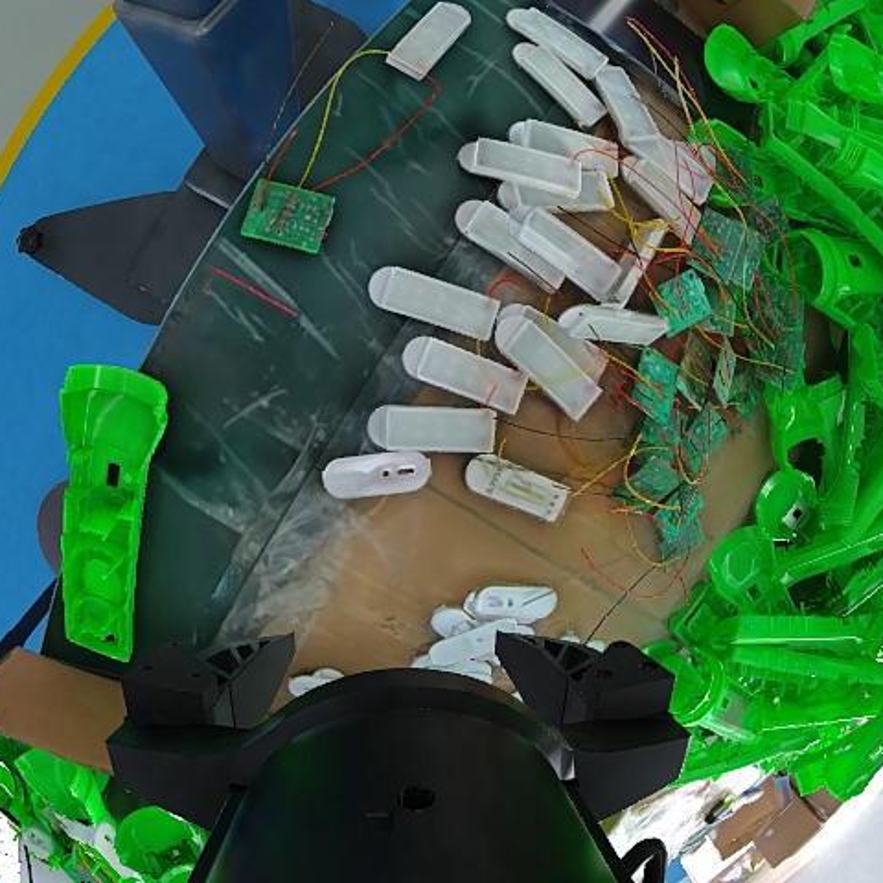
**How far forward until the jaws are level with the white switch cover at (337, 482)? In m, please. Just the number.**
0.024

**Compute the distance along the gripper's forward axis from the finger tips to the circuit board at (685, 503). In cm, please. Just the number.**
4.1

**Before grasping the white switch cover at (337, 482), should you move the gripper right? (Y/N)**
N

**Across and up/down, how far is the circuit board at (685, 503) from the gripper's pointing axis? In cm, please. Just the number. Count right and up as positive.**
(+17.0, +4.8)

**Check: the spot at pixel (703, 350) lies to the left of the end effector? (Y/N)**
N

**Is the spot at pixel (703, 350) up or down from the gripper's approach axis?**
up

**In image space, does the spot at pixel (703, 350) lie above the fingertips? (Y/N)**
Y

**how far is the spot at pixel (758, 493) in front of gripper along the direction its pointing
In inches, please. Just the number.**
2.4

